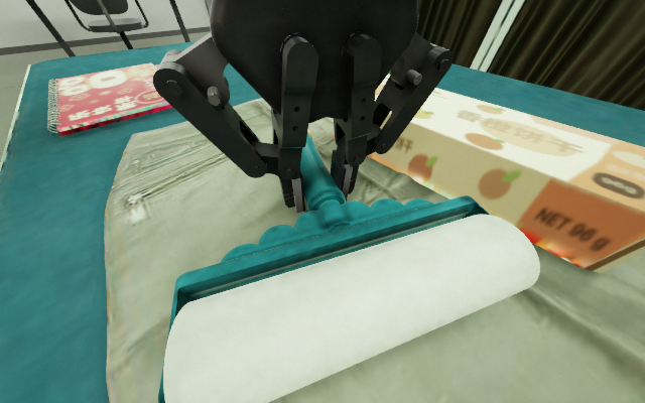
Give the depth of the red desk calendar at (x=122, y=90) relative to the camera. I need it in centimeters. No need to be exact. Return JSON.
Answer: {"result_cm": 31}
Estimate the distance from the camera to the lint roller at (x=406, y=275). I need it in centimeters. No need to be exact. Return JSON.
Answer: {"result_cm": 8}
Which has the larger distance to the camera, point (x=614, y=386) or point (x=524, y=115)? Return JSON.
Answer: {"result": "point (x=524, y=115)"}
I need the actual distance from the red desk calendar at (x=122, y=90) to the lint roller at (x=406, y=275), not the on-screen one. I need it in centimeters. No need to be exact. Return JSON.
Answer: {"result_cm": 46}
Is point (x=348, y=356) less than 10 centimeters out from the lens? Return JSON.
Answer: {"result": true}
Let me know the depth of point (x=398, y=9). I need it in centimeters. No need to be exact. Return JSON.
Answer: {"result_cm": 8}
